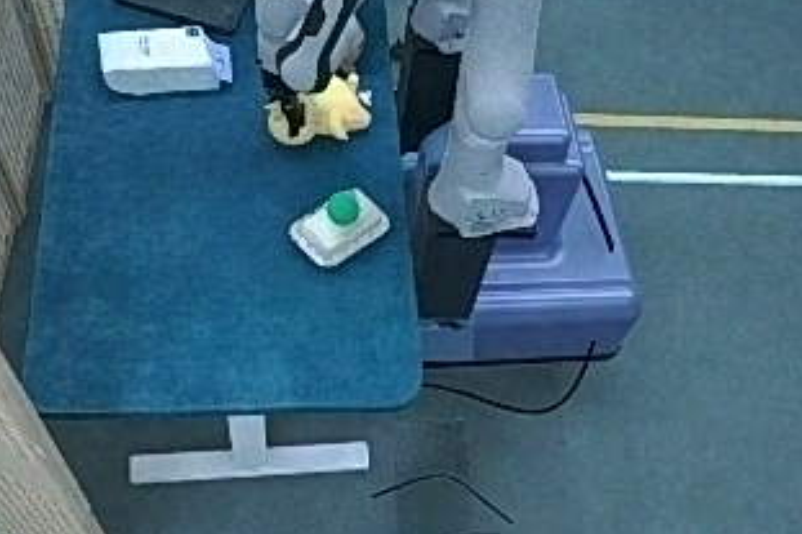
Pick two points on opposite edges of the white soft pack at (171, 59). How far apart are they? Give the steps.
Physical size ≈ 26.2 cm
Edge pixels: (103, 65), (229, 55)
Size in pixels = √((229 − 103)² + (65 − 55)²) = 126 px
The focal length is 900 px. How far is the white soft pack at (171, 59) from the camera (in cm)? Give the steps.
Distance from the camera = focal length × physical size ÷ size in pixels = 900 × 26.2 ÷ 126 = 187.1 cm
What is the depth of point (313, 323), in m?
1.673
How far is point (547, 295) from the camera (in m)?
2.165
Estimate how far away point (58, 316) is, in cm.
162.5
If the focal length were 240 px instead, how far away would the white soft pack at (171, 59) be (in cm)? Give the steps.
Distance from the camera = focal length × physical size ÷ size in pixels = 240 × 26.2 ÷ 126 = 49.9 cm
